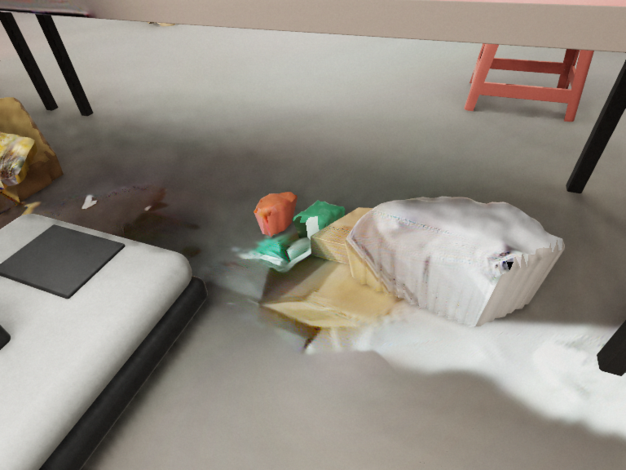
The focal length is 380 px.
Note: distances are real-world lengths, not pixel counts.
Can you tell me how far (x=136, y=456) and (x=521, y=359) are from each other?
2.441ft

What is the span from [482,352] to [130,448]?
0.69 m

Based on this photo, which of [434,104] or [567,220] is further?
[434,104]

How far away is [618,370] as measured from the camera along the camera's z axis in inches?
28.64

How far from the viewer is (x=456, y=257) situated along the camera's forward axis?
72.8 cm

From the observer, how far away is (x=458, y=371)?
0.76 m

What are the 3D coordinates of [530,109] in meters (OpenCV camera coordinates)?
(0.919, -0.530, 1.620)

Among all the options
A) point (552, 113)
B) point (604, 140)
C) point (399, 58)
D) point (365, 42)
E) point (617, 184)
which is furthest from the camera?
point (365, 42)

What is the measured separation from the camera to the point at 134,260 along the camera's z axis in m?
0.76

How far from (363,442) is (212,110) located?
1.52 meters

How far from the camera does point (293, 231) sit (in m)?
1.09

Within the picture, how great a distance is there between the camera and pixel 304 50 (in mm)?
2372

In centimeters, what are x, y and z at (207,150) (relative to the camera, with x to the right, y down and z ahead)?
(-40.4, -32.3, 146.6)

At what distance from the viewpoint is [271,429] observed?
68.7 centimetres

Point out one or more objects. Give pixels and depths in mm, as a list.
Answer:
- white bag [470, 270]: 720 mm
- orange bag [271, 219]: 1018 mm

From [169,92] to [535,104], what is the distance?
171.6 cm

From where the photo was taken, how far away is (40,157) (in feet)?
4.21

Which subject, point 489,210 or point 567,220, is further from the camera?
point 567,220
